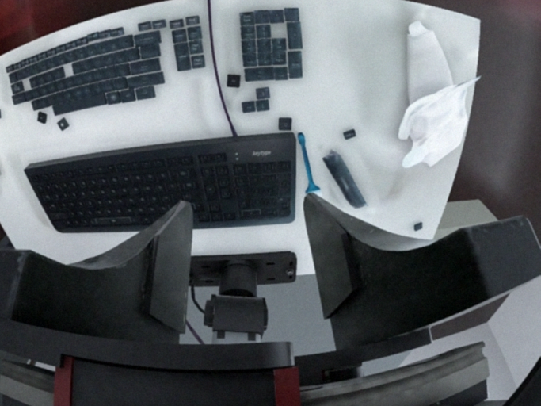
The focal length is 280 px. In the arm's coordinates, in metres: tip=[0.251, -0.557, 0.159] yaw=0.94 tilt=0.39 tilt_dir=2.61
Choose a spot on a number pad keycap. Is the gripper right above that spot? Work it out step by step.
Number pad keycap: at (292, 25)
Going straight down, the gripper lands at: (246, 95)
Gap right in the image ≈ 0.058 m
Gap up in the image ≈ 0.083 m
Image right, in the arm's axes = (cos(yaw), sin(yaw)) = (cos(0.94), sin(0.94)) = (0.590, 0.808)
Image up, in the arm's axes = (-sin(yaw), cos(yaw)) = (-0.808, 0.590)
Move = gap right × image right + gap up × image up = 0.058 × (0.590, 0.808) + 0.083 × (-0.808, 0.590) = (-0.033, 0.096) m
New position = tip + move = (0.251, -0.557) + (-0.033, 0.096) = (0.218, -0.461) m
Distance to move = √((-0.033)² + 0.096²) = 0.102 m
Lined up (within 0.02 m)? 0.102 ≥ 0.02, so no
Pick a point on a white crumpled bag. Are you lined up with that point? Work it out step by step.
White crumpled bag: at (439, 130)
Going straight down, the gripper lands at: (246, 95)
Gap right in the image ≈ 0.255 m
Gap up in the image ≈ -0.033 m
Image right, in the arm's axes = (cos(yaw), sin(yaw)) = (cos(0.94), sin(0.94)) = (0.590, 0.808)
Image up, in the arm's axes = (-sin(yaw), cos(yaw)) = (-0.808, 0.590)
Move = gap right × image right + gap up × image up = 0.255 × (0.590, 0.808) + (-0.033) × (-0.808, 0.590) = (0.177, 0.187) m
New position = tip + move = (0.251, -0.557) + (0.177, 0.187) = (0.428, -0.370) m
Distance to move = √(0.177² + 0.187²) = 0.257 m
Lined up (within 0.02 m)? 0.257 ≥ 0.02, so no
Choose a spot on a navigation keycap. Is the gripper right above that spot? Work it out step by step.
Navigation keycap: at (180, 54)
Going straight down, the gripper lands at: (246, 95)
Gap right in the image ≈ -0.072 m
Gap up in the image ≈ 0.059 m
Image right, in the arm's axes = (cos(yaw), sin(yaw)) = (cos(0.94), sin(0.94)) = (0.590, 0.808)
Image up, in the arm's axes = (-sin(yaw), cos(yaw)) = (-0.808, 0.590)
Move = gap right × image right + gap up × image up = -0.072 × (0.590, 0.808) + 0.059 × (-0.808, 0.590) = (-0.090, -0.023) m
New position = tip + move = (0.251, -0.557) + (-0.090, -0.023) = (0.161, -0.580) m
Distance to move = √((-0.090)² + (-0.023)²) = 0.093 m
Lined up (within 0.02 m)? 0.093 ≥ 0.02, so no
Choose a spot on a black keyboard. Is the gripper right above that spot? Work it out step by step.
Black keyboard: at (222, 196)
Going straight down, the gripper lands at: (246, 95)
Gap right in the image ≈ -0.041 m
Gap up in the image ≈ -0.137 m
Image right, in the arm's axes = (cos(yaw), sin(yaw)) = (cos(0.94), sin(0.94)) = (0.590, 0.808)
Image up, in the arm's axes = (-sin(yaw), cos(yaw)) = (-0.808, 0.590)
Move = gap right × image right + gap up × image up = -0.041 × (0.590, 0.808) + (-0.137) × (-0.808, 0.590) = (0.087, -0.114) m
New position = tip + move = (0.251, -0.557) + (0.087, -0.114) = (0.338, -0.671) m
Distance to move = √(0.087² + (-0.114)²) = 0.143 m
Lined up (within 0.02 m)? 0.143 ≥ 0.02, so no
